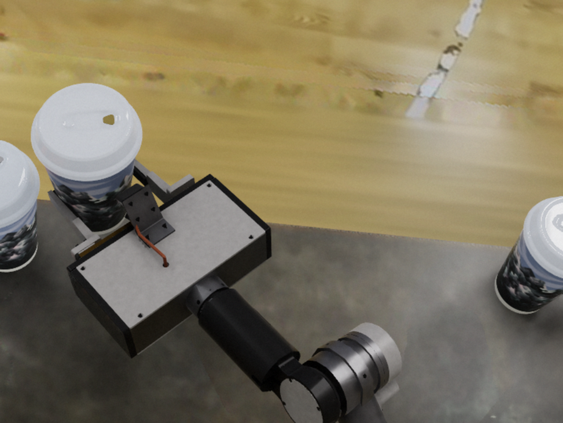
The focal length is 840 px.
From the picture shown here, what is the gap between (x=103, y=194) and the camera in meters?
0.733

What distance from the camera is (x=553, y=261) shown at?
0.821 metres

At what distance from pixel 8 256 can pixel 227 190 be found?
25.7 cm

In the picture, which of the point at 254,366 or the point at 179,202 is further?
the point at 179,202

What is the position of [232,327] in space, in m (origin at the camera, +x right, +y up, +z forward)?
(-0.039, -0.091, 0.662)

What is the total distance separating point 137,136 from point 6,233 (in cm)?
18.2

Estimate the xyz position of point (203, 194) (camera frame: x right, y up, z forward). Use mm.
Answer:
(-69, 14, 741)

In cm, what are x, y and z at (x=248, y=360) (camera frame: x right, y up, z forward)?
(-2.5, -11.5, 65.1)

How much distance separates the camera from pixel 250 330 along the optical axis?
25.90 inches

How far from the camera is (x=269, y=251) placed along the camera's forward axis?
2.437ft

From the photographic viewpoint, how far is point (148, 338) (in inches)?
27.13

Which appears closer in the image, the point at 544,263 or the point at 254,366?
the point at 254,366

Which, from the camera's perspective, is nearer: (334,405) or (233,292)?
(334,405)

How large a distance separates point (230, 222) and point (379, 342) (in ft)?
0.536

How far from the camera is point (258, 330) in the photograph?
0.659m

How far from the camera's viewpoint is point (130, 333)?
0.665m

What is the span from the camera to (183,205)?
73.4cm

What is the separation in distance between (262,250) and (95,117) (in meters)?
0.180

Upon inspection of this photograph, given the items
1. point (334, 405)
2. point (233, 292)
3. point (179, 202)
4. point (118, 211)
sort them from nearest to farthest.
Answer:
point (334, 405), point (233, 292), point (179, 202), point (118, 211)

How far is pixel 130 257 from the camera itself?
70.0cm

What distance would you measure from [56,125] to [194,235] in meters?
0.145

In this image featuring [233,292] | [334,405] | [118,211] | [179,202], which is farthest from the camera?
[118,211]

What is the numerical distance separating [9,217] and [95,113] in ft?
0.471
